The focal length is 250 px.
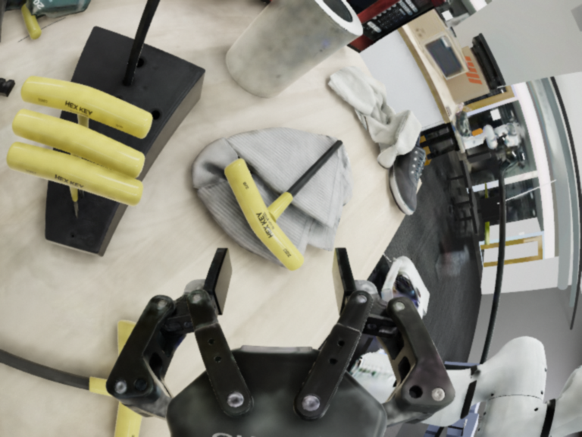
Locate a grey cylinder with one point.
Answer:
(273, 53)

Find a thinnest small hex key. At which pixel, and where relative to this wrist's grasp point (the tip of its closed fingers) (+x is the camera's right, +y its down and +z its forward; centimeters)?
(60,168), offset (-9.7, -4.5, -8.6)

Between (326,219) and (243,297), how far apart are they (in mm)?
133

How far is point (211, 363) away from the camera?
80 mm

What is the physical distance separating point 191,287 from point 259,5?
489 mm

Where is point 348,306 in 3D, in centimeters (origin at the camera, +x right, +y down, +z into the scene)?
(2.7, 4.1, 11.0)

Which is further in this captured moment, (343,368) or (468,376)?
(468,376)

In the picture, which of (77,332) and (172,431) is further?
(77,332)

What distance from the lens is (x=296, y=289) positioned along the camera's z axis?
0.302m

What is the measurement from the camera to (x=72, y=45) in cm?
15.4

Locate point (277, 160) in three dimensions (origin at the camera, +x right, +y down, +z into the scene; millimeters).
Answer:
(-15, -64, 275)

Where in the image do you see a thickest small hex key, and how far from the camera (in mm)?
(105,105), 87 mm

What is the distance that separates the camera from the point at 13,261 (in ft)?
0.375

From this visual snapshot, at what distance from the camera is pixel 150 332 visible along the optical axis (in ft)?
0.307

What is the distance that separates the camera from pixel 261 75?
273 millimetres

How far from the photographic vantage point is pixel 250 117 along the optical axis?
30.0 cm

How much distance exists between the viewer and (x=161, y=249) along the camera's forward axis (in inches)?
8.23

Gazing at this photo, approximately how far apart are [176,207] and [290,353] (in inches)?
7.22

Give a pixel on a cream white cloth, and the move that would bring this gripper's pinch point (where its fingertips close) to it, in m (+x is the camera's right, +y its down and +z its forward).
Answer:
(370,100), offset (0.166, -0.259, 0.289)

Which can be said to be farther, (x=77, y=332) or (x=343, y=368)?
(x=77, y=332)

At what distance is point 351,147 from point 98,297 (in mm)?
431
